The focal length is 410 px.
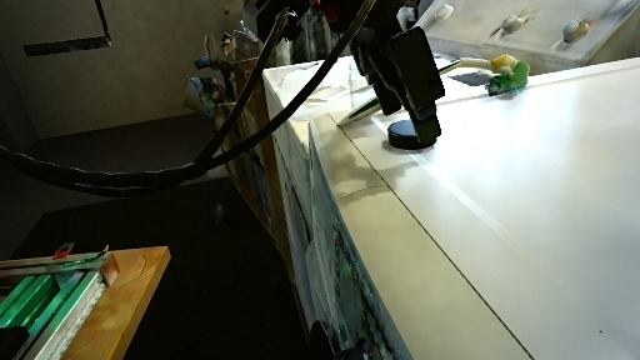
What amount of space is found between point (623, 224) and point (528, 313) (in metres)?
0.115

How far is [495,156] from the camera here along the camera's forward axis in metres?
0.371

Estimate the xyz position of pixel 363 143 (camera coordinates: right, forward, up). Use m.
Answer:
(0.046, 0.430, 0.039)

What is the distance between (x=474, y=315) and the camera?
20.9cm

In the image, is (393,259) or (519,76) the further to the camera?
(519,76)

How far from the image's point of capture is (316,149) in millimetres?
443

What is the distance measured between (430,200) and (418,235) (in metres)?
0.048

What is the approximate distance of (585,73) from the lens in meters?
0.561

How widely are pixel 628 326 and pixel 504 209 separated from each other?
11.2 cm

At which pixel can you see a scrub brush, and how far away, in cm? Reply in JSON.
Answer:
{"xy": [511, 79], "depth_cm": 51.5}

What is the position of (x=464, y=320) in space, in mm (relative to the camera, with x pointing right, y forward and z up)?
(74, 207, -72)

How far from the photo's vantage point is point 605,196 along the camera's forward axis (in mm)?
295

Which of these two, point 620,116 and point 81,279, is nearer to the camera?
point 620,116

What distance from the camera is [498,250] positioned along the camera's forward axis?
0.829 feet

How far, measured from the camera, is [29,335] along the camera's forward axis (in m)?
0.504

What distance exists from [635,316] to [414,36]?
0.719 feet

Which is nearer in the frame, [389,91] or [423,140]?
[423,140]

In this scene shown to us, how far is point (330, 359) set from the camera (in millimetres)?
371
